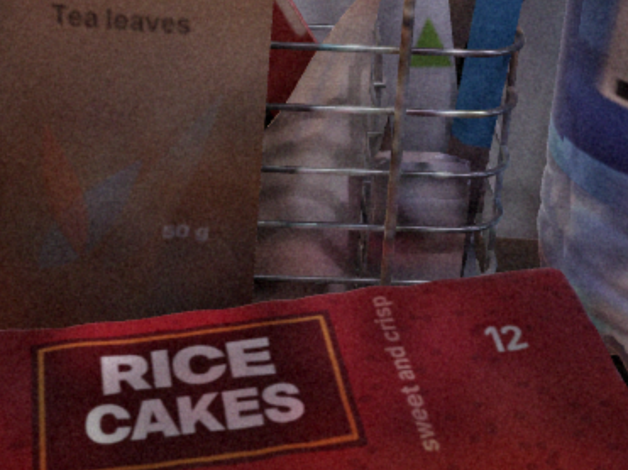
Seen from the camera, the metal wire basket seen at (347,48) lies at a depth of 46 centimetres.
The Euclidean distance from the brown paper packet seen at (124,230) to the metal wire basket seen at (347,48) measures 10 centimetres.
The surface at (435,404) has a depth from the camera of 42 centimetres.
The z-distance from the camera to the surface at (341,222) is 50 centimetres.
The 3D distance between the surface at (341,222) and the surface at (435,404) comes to 10 centimetres.
